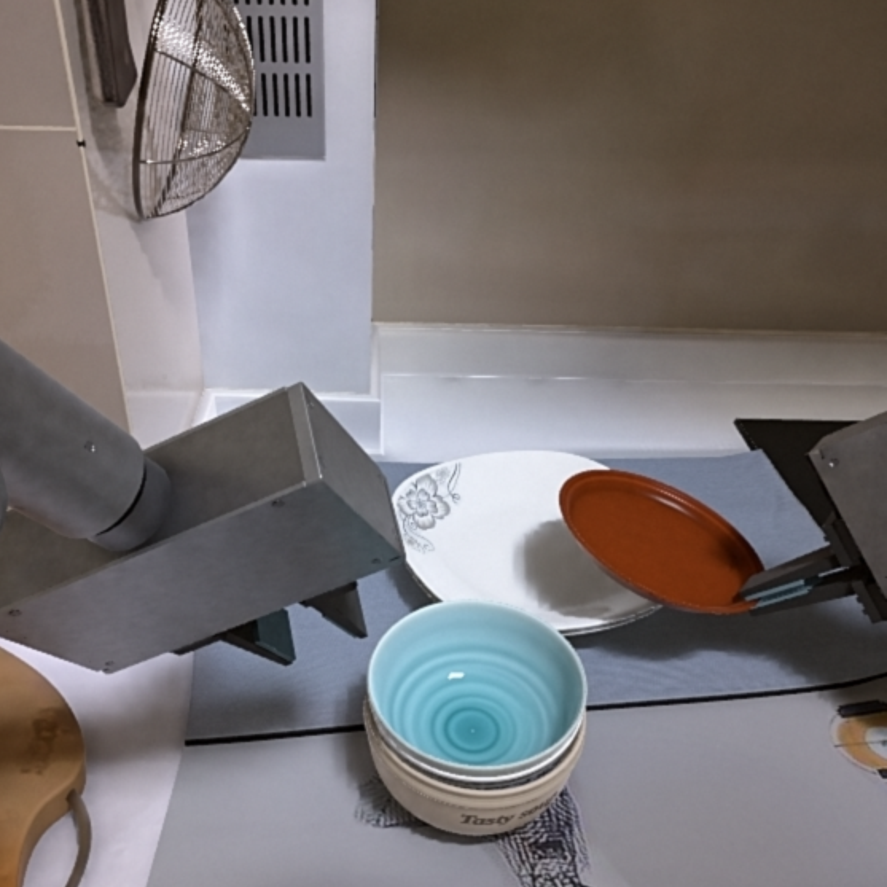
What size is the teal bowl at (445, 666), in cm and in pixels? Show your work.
Physical size ≈ 12.0 cm
Opposite edges: (367, 687), (587, 687)
Size in the image = 587 - 367 = 220 px
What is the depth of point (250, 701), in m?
0.564
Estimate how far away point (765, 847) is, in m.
0.488
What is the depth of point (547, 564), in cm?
66.1
